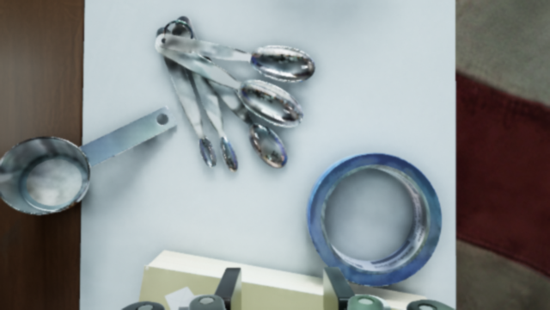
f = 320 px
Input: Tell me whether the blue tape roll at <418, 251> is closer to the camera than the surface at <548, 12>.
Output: yes
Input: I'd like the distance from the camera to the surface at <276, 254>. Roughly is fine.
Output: Roughly 25 centimeters from the viewpoint.
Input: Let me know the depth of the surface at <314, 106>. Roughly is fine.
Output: 25 centimeters.
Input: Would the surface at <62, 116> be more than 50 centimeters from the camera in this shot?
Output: no
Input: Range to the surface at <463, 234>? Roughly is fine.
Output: About 65 centimeters.
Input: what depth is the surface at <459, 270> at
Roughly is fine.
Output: 65 centimeters from the camera.
